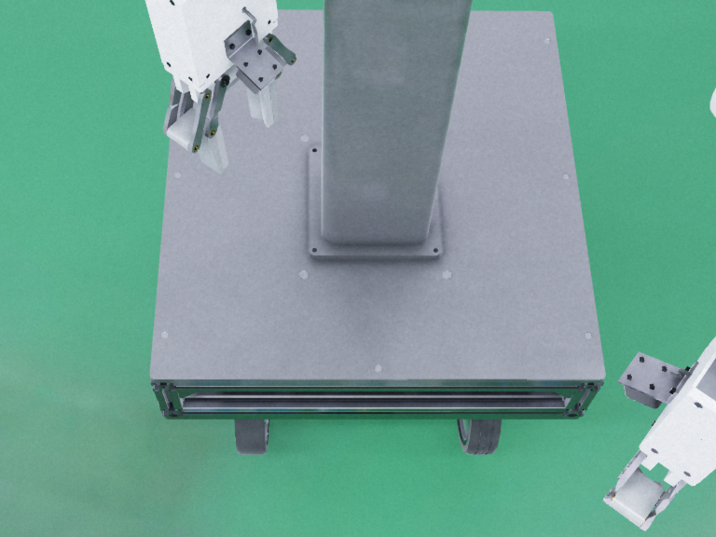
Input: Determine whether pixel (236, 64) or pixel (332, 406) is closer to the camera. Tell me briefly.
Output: Closer: pixel (236, 64)
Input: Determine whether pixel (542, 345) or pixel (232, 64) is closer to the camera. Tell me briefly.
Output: Closer: pixel (232, 64)
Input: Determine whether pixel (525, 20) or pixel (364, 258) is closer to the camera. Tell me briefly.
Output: Closer: pixel (364, 258)
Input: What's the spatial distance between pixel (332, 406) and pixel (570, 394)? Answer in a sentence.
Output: That's roughly 0.31 m.
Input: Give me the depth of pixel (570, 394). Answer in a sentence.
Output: The camera is 1.32 m from pixel (570, 394).
